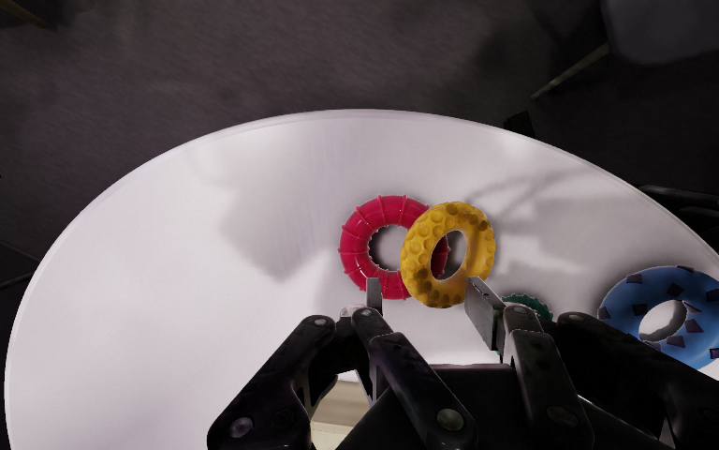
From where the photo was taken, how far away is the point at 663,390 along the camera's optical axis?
3.29 inches

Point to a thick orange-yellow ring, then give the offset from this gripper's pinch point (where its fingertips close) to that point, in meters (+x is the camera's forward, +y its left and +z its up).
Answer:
[443,217], offset (0.047, -0.026, 0.043)

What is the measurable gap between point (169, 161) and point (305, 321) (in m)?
0.24

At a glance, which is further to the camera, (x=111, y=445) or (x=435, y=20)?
(x=435, y=20)

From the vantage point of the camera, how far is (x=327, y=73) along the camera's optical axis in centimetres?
122.0

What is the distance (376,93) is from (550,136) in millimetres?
725

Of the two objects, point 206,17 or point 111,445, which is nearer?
point 111,445

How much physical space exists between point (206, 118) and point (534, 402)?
1527 millimetres

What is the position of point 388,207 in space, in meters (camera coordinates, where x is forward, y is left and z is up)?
(0.237, -0.024, 0.014)

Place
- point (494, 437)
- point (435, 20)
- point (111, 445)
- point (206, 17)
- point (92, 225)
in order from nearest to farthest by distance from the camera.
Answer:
point (494, 437) < point (92, 225) < point (111, 445) < point (435, 20) < point (206, 17)

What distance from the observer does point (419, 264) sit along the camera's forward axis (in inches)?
8.44

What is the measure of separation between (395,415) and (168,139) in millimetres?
1616

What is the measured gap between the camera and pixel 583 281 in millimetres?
259

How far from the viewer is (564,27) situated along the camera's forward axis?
110.3cm

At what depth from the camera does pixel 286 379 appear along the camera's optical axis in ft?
0.28

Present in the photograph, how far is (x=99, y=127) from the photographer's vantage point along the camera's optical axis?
1369mm

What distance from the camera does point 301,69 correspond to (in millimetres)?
1226

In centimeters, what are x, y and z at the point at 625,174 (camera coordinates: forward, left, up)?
(119.9, -108.5, 20.4)
